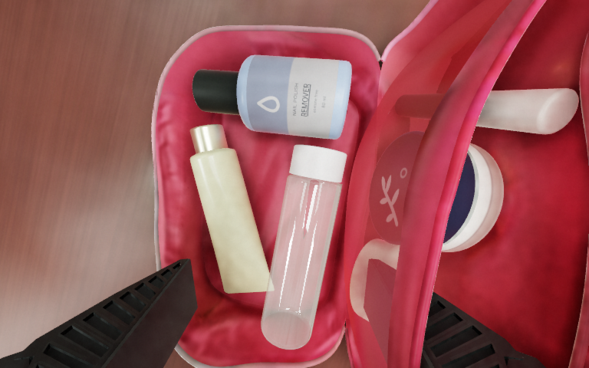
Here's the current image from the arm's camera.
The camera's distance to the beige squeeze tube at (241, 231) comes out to 15.0 centimetres.
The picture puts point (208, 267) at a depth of 17.4 centimetres.
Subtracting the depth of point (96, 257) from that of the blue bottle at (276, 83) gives -8.0 centimetres.
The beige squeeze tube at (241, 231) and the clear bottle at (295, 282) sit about 5.2 centimetres from each other.
